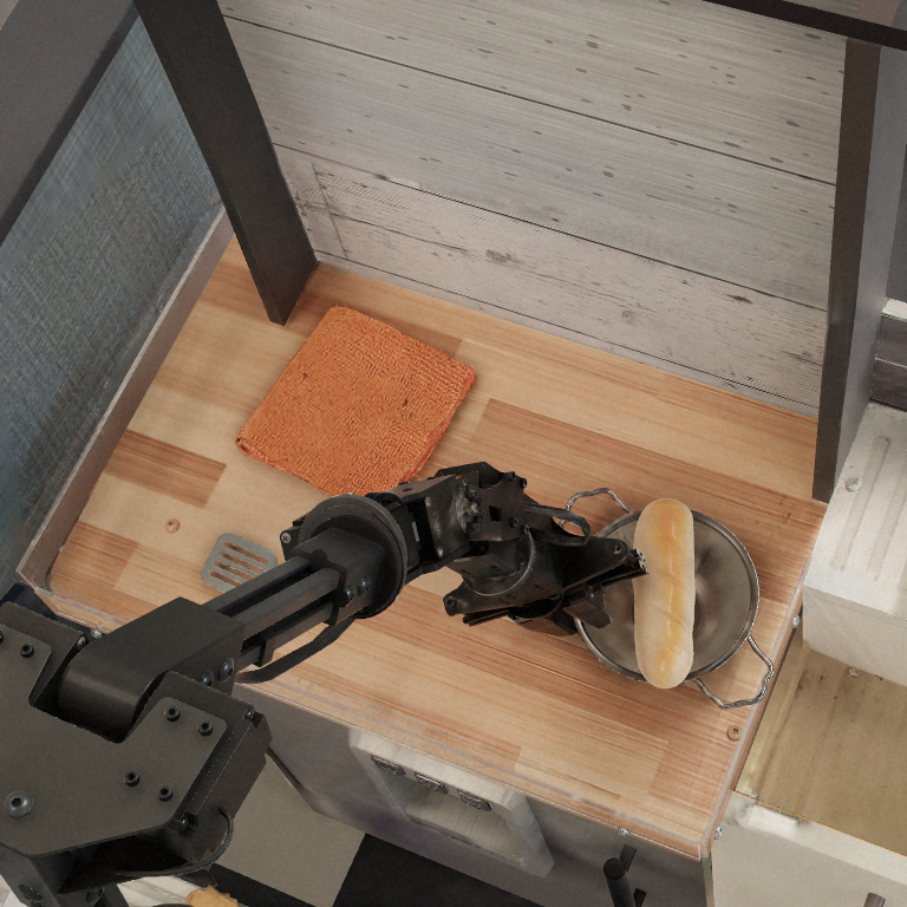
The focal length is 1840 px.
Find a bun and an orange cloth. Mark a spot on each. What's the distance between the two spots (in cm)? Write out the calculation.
Bun: at (667, 543), depth ≈ 93.5 cm
Orange cloth: at (363, 415), depth ≈ 104.4 cm
Difference across the image ≈ 17.4 cm
Depth difference = 104.4 - 93.5 = 10.9 cm
Straight-line distance = √(difference across the image² + depth difference²) = √(17.4² + 10.9²) = 20.5 cm
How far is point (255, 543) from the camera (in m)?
1.022
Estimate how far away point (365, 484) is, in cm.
102.6
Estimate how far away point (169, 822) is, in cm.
55.5
